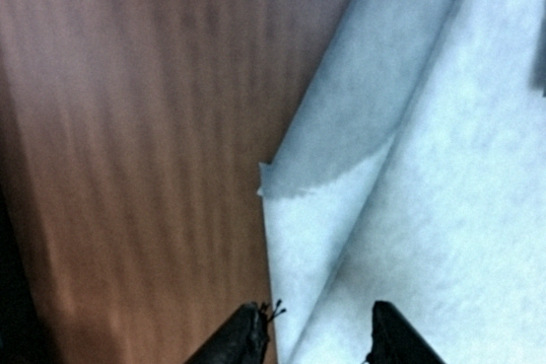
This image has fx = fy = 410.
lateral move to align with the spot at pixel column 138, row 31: 4.3 cm left
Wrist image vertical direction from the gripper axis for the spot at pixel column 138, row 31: up
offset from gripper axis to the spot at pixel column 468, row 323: 4.8 cm right; 3.0 cm down
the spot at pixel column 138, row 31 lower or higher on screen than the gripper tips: higher
